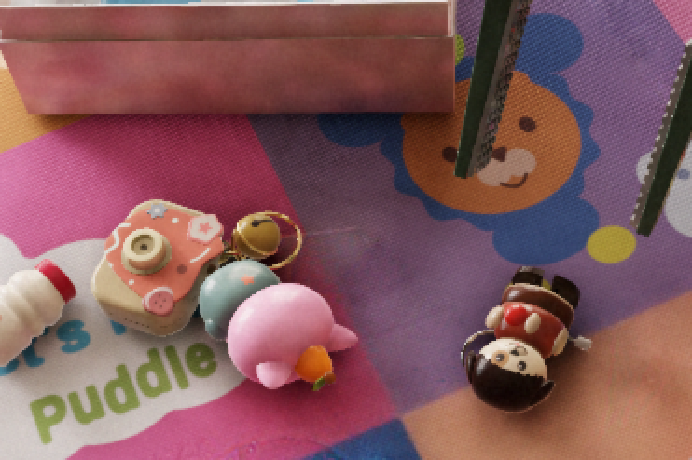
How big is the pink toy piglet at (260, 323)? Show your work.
Real size ≈ 6.2 cm
Endpoints: (199, 292), (329, 359)
Apparent size = √((329 - 199)² + (359 - 292)²) = 146 px
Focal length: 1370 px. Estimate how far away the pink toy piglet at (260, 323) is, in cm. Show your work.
Depth = focal length · real size / apparent size = 1370 · 6.2 / 146 = 58.2 cm
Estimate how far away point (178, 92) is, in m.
0.620
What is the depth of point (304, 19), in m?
0.577
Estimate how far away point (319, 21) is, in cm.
57.7
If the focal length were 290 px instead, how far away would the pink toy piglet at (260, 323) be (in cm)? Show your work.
Depth = focal length · real size / apparent size = 290 · 6.2 / 146 = 12.3 cm
